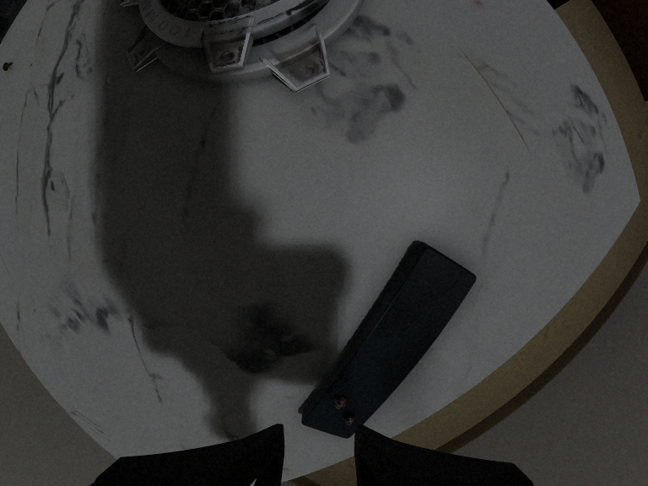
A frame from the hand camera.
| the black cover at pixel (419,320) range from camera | 12.0 cm |
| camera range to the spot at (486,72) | 10.3 cm |
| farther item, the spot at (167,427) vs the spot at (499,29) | the spot at (167,427) |
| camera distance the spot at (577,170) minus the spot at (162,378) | -3.2 cm |
